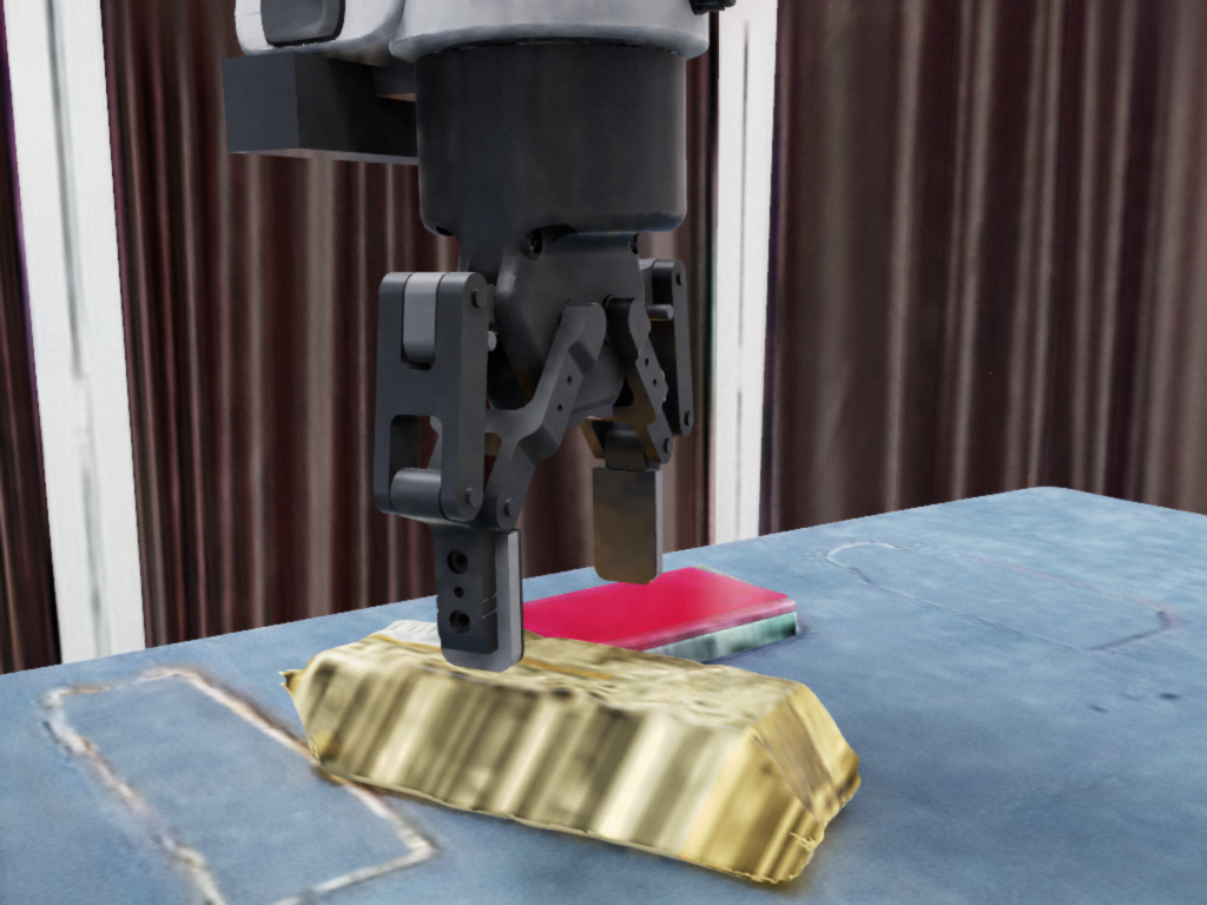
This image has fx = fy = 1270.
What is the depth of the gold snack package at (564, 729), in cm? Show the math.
True size ≈ 16.9 cm
Opposite edges: (306, 666), (849, 799)
Size in the image = sqrt((849 - 306)^2 + (799 - 666)^2) = 559 px
Distance from the camera = focal length * true size / size in the image = 1270 * 16.9 / 559 = 38.4 cm
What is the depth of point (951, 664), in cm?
50.3
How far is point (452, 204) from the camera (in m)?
0.332
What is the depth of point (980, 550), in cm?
67.2
